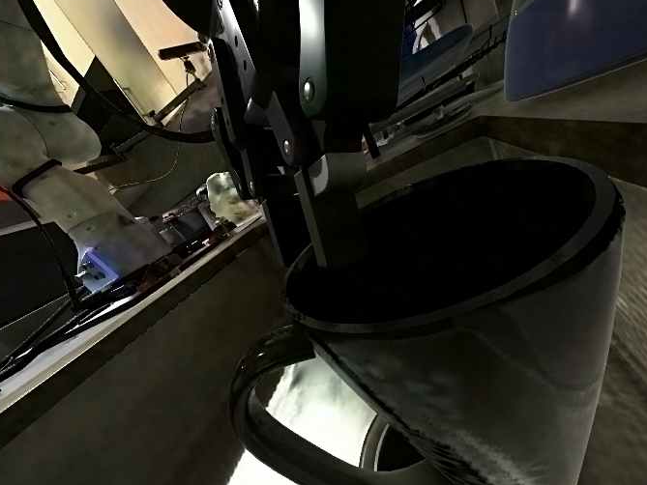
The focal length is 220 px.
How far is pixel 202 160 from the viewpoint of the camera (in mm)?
1593

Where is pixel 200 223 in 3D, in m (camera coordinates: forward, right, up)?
(1.375, -0.746, 0.108)

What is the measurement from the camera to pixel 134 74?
3.587 feet

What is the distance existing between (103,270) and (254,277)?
0.371 metres

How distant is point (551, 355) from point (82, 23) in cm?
181.9

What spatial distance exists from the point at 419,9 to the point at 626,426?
45.3cm

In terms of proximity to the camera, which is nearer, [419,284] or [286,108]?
[286,108]

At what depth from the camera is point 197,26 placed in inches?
4.37

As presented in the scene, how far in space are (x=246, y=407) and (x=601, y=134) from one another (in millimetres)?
165

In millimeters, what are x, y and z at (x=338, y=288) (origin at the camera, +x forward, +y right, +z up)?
(103, 8, -23)

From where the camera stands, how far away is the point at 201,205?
1222mm

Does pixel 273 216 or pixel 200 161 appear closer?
pixel 273 216

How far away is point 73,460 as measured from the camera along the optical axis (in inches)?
7.48

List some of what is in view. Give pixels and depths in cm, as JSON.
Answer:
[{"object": "black mug", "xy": [497, 321], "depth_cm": 2.9}]

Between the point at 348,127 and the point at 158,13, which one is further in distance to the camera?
the point at 158,13

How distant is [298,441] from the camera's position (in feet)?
0.300

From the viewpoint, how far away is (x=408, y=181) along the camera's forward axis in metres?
0.294

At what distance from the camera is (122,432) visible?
0.709 feet
